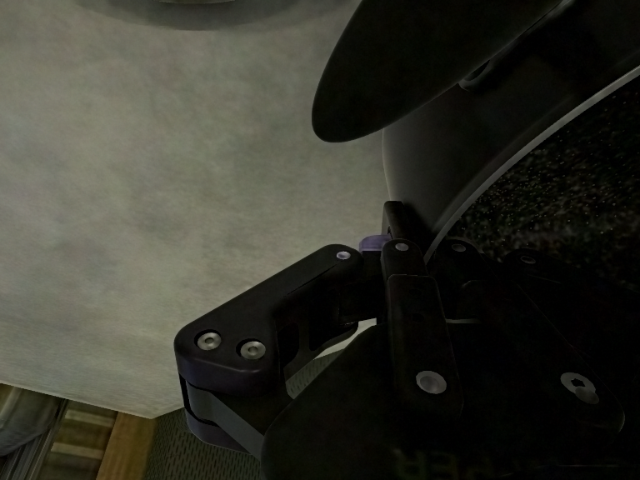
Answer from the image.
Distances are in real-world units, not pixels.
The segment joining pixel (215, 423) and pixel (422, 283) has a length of 5.7 centimetres.
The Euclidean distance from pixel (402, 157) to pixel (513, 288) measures 7.7 centimetres.
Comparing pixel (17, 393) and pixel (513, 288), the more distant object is pixel (17, 393).
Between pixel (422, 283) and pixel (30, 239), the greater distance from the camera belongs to pixel (30, 239).
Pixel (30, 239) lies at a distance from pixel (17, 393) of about 79.1 centimetres.
